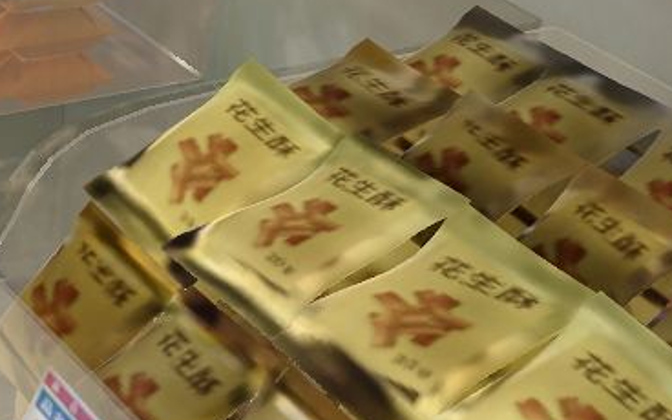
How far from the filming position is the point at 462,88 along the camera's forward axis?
54.1cm

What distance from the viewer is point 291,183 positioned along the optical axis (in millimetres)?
468

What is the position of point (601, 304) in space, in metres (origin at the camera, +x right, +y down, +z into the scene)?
(0.082, 0.029, 0.405)

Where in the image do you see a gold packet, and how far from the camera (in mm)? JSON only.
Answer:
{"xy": [391, 327], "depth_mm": 395}

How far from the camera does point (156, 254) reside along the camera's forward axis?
18.09 inches

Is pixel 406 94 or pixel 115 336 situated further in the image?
pixel 406 94

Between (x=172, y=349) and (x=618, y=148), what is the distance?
0.632 feet

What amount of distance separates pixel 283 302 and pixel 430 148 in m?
0.105

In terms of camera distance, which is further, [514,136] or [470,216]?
[514,136]

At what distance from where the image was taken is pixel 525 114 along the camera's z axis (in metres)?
0.516

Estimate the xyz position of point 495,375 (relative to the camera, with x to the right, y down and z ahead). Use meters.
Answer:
(0.051, 0.053, 0.419)

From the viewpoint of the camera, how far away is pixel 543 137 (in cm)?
49.2

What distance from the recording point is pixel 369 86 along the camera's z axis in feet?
1.709

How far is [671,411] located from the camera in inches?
14.83

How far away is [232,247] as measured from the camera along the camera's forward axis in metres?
0.431

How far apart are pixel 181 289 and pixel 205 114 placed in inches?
2.84

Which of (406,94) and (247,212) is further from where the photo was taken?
(406,94)

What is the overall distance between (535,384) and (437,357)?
3.1cm
